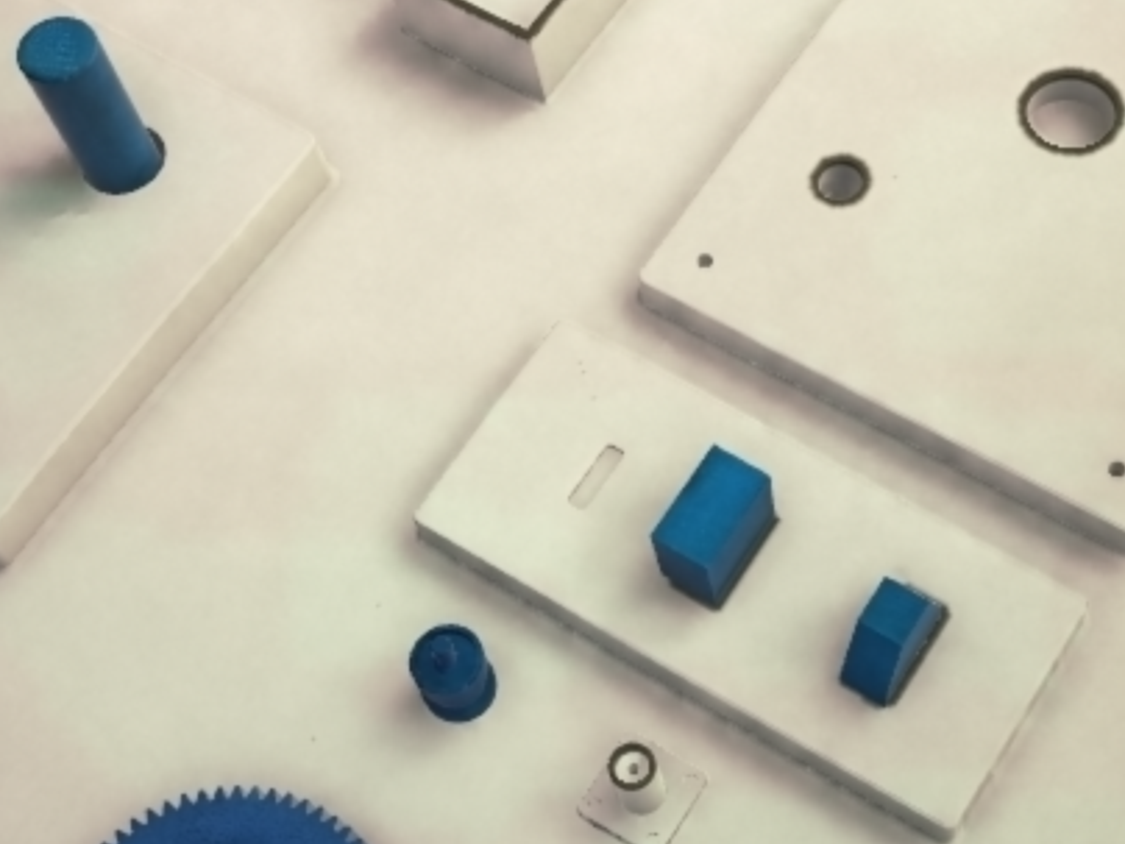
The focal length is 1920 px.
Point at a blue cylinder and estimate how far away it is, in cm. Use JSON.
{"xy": [71, 82], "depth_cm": 35.8}
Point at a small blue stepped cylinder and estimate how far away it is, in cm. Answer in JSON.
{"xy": [460, 658], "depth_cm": 34.0}
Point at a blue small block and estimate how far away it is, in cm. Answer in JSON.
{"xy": [744, 508], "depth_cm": 33.5}
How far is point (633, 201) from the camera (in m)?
0.395
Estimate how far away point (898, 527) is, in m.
0.350
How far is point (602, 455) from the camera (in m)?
0.362
